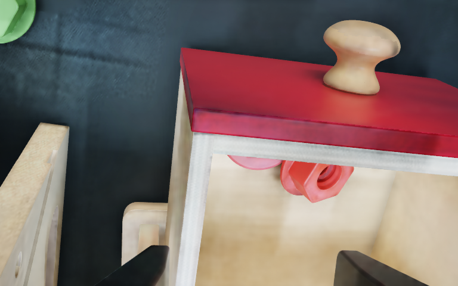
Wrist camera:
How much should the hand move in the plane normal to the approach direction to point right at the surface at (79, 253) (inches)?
left by 2.9, then down by 2.4
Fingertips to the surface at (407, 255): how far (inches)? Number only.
5.2
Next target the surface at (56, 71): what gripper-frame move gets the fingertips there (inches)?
left by 2.8, then up by 1.3, then forward by 4.5
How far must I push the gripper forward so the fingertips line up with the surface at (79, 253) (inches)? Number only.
5.1
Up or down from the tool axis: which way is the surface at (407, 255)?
down
